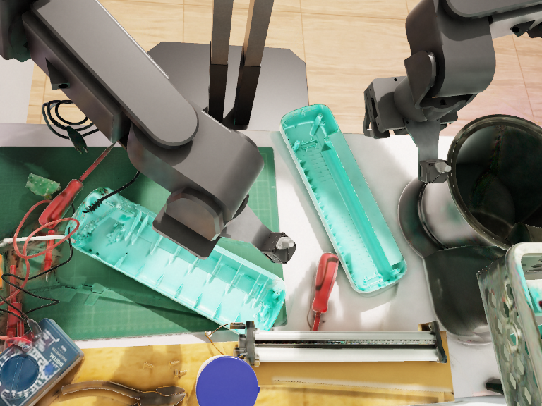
Which object, the red screwdriver at pixel 323,273 or the long narrow bar at pixel 248,349, has more distance to the camera? red screwdriver
Give me the depth of the dark cutting pliers at pixel 173,400. Measure in cm. Just the number. 56.9
Quick one: the teal housing at pixel 336,161 nearer the lens than the point at 269,41? (yes/no) yes
Let me know the depth of the black power cord at pixel 80,142. Measure in cm. Just the number. 72.3
